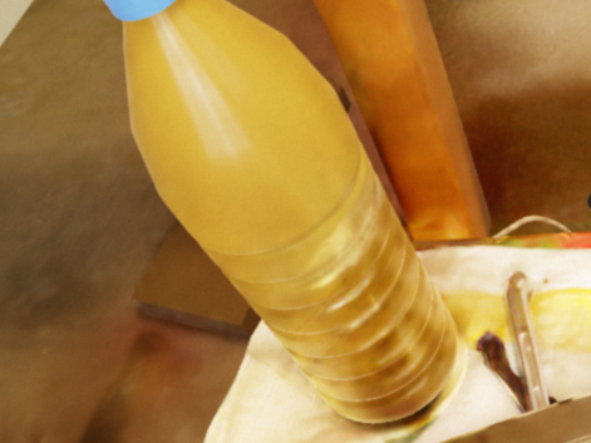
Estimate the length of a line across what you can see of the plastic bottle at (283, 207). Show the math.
Real size: about 8.1 cm
Endpoints: (207, 253), (368, 157)
Size in pixels = sqrt((368 - 207)^2 + (253 - 157)^2) = 187 px
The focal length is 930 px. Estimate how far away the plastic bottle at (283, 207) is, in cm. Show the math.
Distance = focal length * real size / size in pixels = 930 * 8.1 / 187 = 40.3 cm
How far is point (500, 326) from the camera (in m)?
0.528
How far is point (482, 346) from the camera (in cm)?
51.8
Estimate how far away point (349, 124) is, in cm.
39.4
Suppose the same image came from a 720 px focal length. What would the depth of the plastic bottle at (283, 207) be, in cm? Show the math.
Distance = focal length * real size / size in pixels = 720 * 8.1 / 187 = 31.2 cm
